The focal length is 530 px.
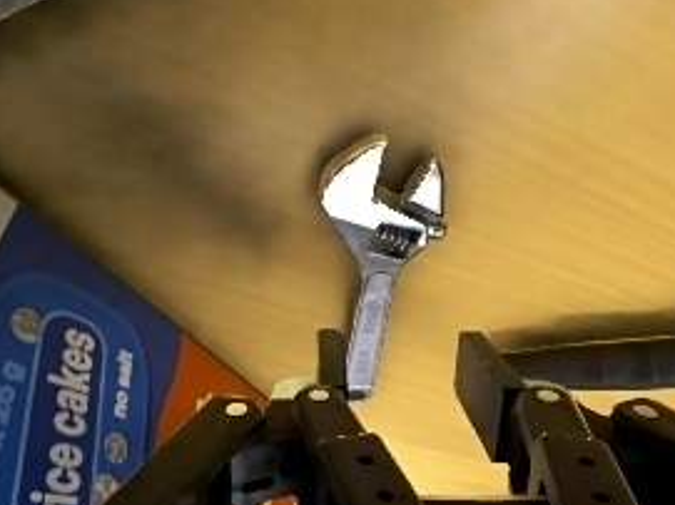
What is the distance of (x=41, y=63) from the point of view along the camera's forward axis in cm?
13.8

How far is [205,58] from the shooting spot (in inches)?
5.51

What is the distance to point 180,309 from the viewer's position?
211 mm

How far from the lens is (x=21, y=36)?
13.3 cm

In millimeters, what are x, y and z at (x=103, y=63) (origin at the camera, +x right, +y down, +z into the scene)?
(-63, -50, 139)

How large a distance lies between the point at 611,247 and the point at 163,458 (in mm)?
170

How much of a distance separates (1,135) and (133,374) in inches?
3.39

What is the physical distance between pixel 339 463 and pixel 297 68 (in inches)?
3.99

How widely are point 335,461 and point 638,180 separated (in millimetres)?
141

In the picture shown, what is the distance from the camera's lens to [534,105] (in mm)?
155

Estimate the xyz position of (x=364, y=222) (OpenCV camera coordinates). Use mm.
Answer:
(8, -9, 168)

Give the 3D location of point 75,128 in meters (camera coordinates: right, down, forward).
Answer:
(-0.077, -0.036, 0.152)

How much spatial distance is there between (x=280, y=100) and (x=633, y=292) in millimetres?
159

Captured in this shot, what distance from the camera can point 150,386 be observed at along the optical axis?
0.607ft

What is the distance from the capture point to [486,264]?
20.0cm

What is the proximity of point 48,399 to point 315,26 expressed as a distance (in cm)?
12.6

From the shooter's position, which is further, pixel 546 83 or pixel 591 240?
pixel 591 240

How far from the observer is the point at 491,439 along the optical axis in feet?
0.451

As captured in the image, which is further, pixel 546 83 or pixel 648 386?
pixel 648 386

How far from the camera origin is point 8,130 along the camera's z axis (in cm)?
15.1
